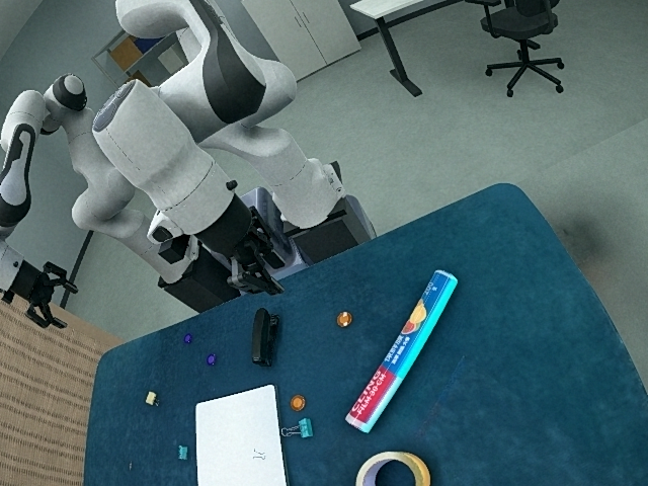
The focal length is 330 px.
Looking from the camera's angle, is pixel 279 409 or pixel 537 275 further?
pixel 279 409

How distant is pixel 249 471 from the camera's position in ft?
1.661

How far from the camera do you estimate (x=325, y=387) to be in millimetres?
560

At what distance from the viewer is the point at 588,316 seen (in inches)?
15.88

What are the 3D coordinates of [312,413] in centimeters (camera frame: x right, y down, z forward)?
(-2.1, 30.7, 53.8)

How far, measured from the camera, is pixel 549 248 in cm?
50.3

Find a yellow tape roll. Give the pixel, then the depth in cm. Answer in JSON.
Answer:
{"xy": [423, 473], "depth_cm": 36.4}

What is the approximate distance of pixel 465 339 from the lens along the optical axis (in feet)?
1.623

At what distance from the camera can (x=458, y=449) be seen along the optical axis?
397 millimetres

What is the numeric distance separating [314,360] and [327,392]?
71mm

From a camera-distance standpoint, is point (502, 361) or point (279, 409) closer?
point (502, 361)

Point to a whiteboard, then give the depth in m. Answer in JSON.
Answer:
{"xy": [222, 447], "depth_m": 0.561}

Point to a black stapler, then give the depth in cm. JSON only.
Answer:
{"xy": [260, 330], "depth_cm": 64.0}

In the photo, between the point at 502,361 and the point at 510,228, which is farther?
the point at 510,228

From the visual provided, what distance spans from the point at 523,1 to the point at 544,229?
1653mm

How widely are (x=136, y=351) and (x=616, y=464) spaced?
117.4cm

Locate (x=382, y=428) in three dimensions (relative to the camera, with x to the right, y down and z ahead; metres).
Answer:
(0.094, 0.301, 0.470)

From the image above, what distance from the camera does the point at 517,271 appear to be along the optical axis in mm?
513

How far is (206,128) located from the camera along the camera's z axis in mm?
360

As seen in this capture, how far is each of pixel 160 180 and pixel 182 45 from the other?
441mm
